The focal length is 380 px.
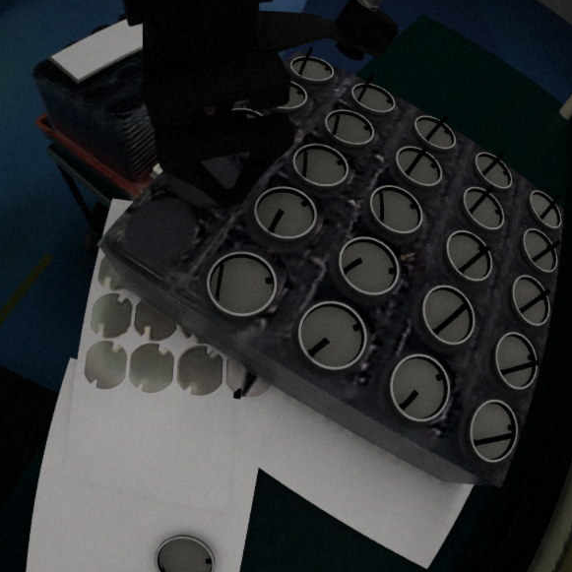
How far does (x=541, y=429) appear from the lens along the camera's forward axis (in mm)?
328

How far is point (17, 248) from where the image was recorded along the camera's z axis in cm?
113.9

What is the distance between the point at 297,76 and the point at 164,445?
371mm

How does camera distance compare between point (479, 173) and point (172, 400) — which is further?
point (479, 173)

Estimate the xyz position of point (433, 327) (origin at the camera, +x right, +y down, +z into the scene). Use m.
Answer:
(0.110, 0.030, 0.268)

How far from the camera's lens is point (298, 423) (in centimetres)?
30.1

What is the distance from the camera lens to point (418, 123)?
35.6cm

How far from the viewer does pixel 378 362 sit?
0.831 ft

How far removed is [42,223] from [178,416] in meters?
1.25

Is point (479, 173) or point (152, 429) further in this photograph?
point (479, 173)

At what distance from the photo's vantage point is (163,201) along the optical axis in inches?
11.12

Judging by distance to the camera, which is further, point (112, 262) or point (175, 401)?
point (175, 401)

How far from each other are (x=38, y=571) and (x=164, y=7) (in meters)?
0.41

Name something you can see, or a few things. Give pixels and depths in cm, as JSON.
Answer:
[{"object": "white sheet", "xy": [316, 446], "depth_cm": 29.5}]

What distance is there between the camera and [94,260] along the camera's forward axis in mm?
1166

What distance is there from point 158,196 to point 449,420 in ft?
0.91

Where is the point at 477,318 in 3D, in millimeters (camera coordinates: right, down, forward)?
(155, 25, 280)

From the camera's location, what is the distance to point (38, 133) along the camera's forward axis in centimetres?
135.1
